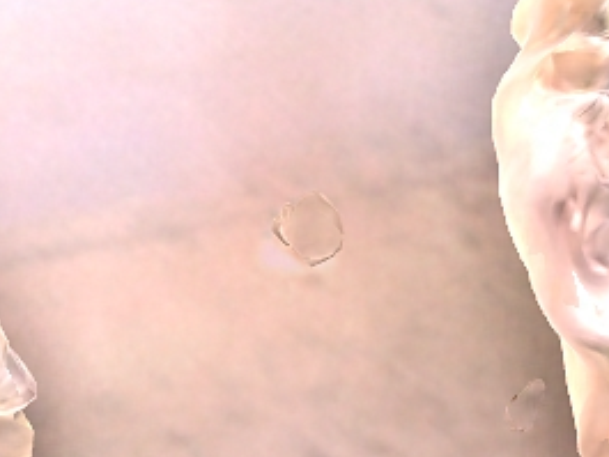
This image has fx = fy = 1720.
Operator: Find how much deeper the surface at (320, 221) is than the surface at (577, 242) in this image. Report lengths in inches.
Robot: 1.9 inches
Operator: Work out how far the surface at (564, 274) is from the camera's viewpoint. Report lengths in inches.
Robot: 7.7 inches
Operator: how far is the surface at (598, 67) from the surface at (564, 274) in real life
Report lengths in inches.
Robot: 1.2 inches
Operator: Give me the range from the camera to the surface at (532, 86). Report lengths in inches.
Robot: 8.3 inches
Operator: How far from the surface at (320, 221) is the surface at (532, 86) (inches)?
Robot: 1.7 inches
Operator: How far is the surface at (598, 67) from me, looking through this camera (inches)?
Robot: 8.3 inches
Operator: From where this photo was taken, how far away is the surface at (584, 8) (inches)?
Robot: 8.7 inches
